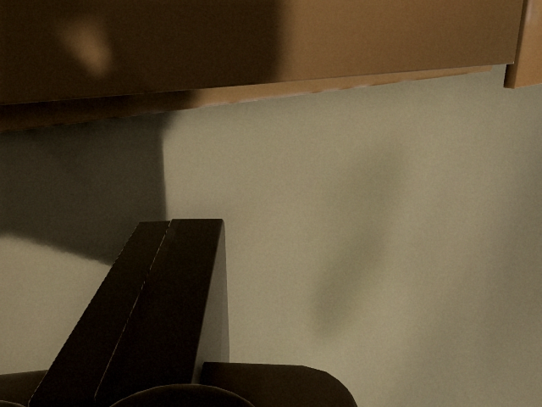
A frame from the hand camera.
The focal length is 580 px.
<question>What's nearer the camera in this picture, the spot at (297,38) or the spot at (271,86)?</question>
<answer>the spot at (297,38)</answer>
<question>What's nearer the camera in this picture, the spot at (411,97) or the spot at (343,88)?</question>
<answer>the spot at (343,88)</answer>
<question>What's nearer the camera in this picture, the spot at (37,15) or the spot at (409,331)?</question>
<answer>the spot at (37,15)</answer>
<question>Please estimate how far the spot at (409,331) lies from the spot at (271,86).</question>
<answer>approximately 0.097 meters</answer>
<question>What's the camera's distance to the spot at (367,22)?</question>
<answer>approximately 0.089 meters</answer>
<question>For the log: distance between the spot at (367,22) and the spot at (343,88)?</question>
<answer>approximately 0.028 meters</answer>
